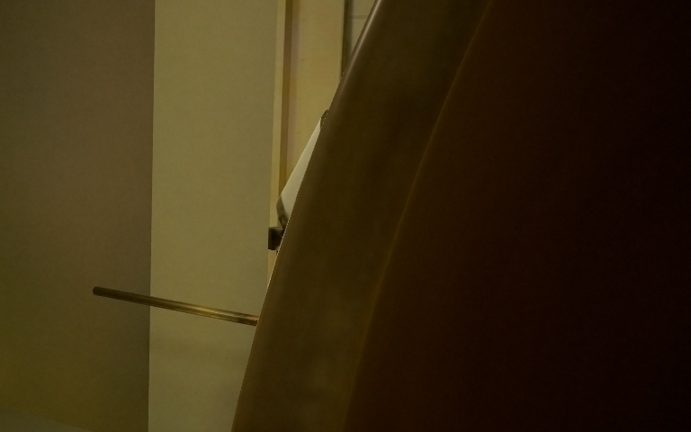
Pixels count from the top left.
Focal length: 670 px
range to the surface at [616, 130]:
13.7 centimeters.
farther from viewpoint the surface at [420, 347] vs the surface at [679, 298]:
The surface at [679, 298].
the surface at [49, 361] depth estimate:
174.5 centimeters.
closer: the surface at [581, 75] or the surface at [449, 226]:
The surface at [449, 226].
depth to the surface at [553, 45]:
9.7 centimeters.
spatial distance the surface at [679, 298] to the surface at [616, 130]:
4.8 centimeters.
